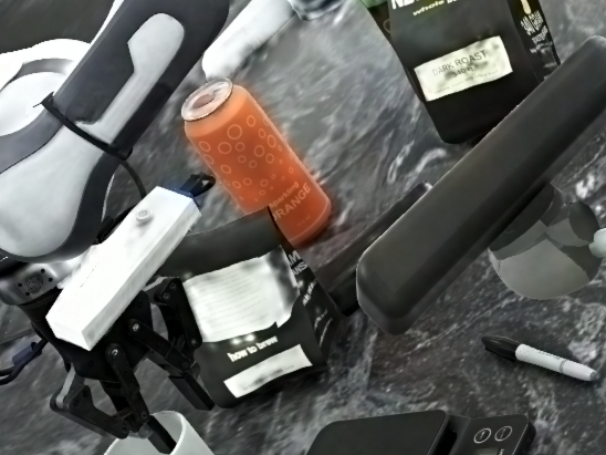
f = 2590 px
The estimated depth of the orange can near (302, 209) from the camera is 2.25 m.
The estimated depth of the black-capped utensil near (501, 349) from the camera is 1.95 m.
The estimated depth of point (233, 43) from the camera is 2.63 m.
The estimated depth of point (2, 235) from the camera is 1.73 m.
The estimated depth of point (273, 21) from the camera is 2.64 m.
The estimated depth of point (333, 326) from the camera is 2.12 m.
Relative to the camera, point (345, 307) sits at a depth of 2.13 m.
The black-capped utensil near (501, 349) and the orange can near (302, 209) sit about 0.35 m from each other.
